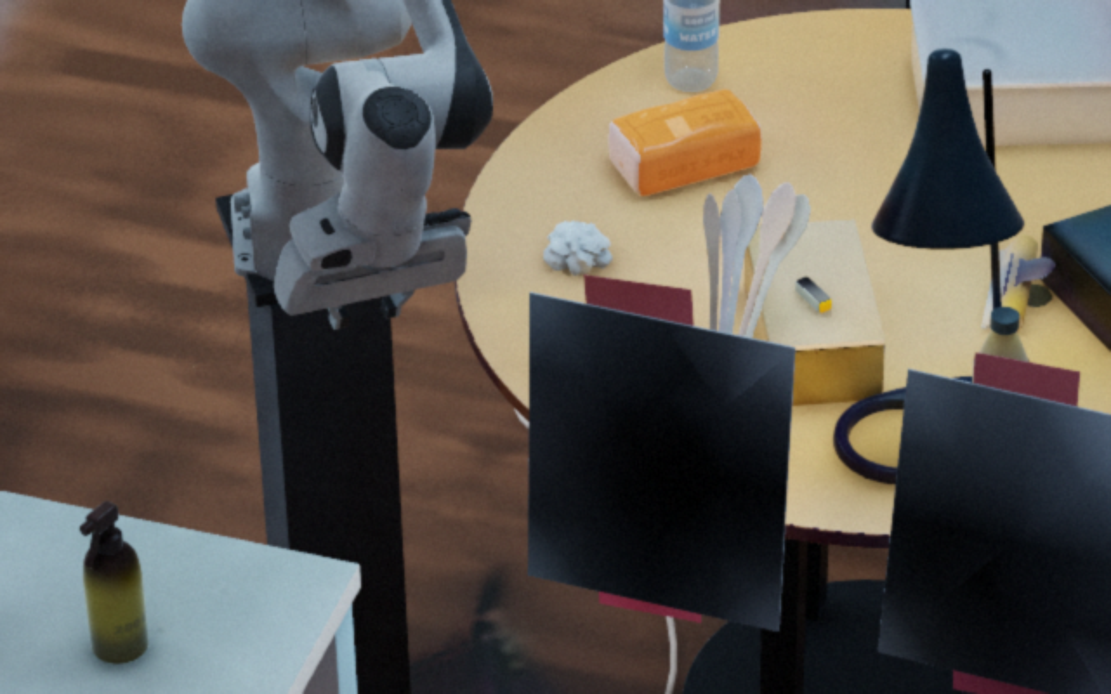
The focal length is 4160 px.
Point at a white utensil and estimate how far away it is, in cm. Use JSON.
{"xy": [783, 207], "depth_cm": 454.6}
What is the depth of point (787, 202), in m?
4.54
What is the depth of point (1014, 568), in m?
3.29
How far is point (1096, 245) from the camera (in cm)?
473.8
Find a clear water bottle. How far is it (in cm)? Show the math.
Position in the image: (686, 66)
Edge pixels: (664, 45), (718, 45)
Span in the image = 718 - 664 = 54 px
Real span ~ 6.6 cm
Depth = focal length * real span / span in the image = 4160 * 6.6 / 54 = 508.4 cm
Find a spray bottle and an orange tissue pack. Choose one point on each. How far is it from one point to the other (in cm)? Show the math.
Spray bottle: pixel (122, 604), depth ~ 423.6 cm
Orange tissue pack: pixel (679, 153), depth ~ 493.0 cm
Offset in the image plane ~ 76.8 cm
Depth offset = 493.0 - 423.6 = 69.4 cm
Distance = sqrt(offset in the image plane**2 + depth offset**2) = sqrt(76.8**2 + 69.4**2) = 103.5 cm
